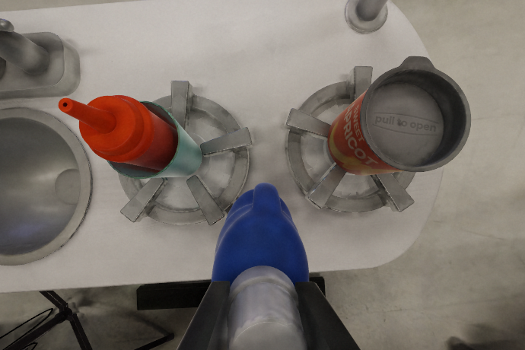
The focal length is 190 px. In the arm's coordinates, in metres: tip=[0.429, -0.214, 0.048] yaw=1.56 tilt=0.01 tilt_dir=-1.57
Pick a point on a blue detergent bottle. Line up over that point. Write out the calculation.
Blue detergent bottle: pixel (256, 220)
Going straight down, the gripper lands at: (263, 305)
Offset right in the picture ~ -0.002 m
Offset up in the picture ~ 0.028 m
Picture right, in the arm's axes = (cos(yaw), sin(yaw)) = (cos(1.56), sin(1.56)) = (0.011, 1.000)
Picture up, in the arm's axes = (-sin(yaw), cos(yaw)) = (-1.000, 0.011)
Move = offset right * picture right + offset up * picture up = -0.002 * (0.011, 1.000) + 0.028 * (-1.000, 0.011) = (-0.028, -0.002) m
Goal = tip + move = (0.429, -0.214) + (-0.028, -0.002) = (0.401, -0.216) m
Length of the move = sqrt((-0.028)**2 + (-0.002)**2) = 0.028 m
Already lined up (within 0.02 m)? 0.028 >= 0.02, so no
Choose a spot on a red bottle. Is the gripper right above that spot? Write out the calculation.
Red bottle: pixel (116, 138)
Going straight down, the gripper lands at: (263, 305)
Offset right in the picture ~ -0.068 m
Offset up in the picture ~ 0.064 m
Picture right, in the arm's axes = (cos(yaw), sin(yaw)) = (cos(1.56), sin(1.56)) = (0.011, 1.000)
Picture up, in the arm's axes = (-sin(yaw), cos(yaw)) = (-1.000, 0.011)
Move = offset right * picture right + offset up * picture up = -0.068 * (0.011, 1.000) + 0.064 * (-1.000, 0.011) = (-0.065, -0.067) m
Goal = tip + move = (0.429, -0.214) + (-0.065, -0.067) = (0.364, -0.281) m
Length of the move = sqrt((-0.065)**2 + (-0.067)**2) = 0.093 m
Lined up (within 0.02 m)? 0.093 >= 0.02, so no
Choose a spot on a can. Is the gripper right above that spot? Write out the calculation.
Can: pixel (361, 157)
Going straight down, the gripper lands at: (263, 305)
Offset right in the picture ~ 0.070 m
Offset up in the picture ~ 0.062 m
Picture right, in the arm's axes = (cos(yaw), sin(yaw)) = (cos(1.56), sin(1.56)) = (0.011, 1.000)
Picture up, in the arm's axes = (-sin(yaw), cos(yaw)) = (-1.000, 0.011)
Move = offset right * picture right + offset up * picture up = 0.070 * (0.011, 1.000) + 0.062 * (-1.000, 0.011) = (-0.061, 0.071) m
Goal = tip + move = (0.429, -0.214) + (-0.061, 0.071) = (0.368, -0.143) m
Length of the move = sqrt((-0.061)**2 + 0.071**2) = 0.094 m
Lined up (within 0.02 m)? 0.094 >= 0.02, so no
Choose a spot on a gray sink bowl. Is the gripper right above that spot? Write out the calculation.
Gray sink bowl: pixel (5, 221)
Going straight down, the gripper lands at: (263, 305)
Offset right in the picture ~ -0.303 m
Offset up in the picture ~ 0.002 m
Picture right, in the arm's axes = (cos(yaw), sin(yaw)) = (cos(1.56), sin(1.56)) = (0.011, 1.000)
Picture up, in the arm's axes = (-sin(yaw), cos(yaw)) = (-1.000, 0.011)
Move = offset right * picture right + offset up * picture up = -0.303 * (0.011, 1.000) + 0.002 * (-1.000, 0.011) = (-0.005, -0.303) m
Goal = tip + move = (0.429, -0.214) + (-0.005, -0.303) = (0.424, -0.517) m
Length of the move = sqrt((-0.005)**2 + (-0.303)**2) = 0.303 m
Lined up (within 0.02 m)? 0.303 >= 0.02, so no
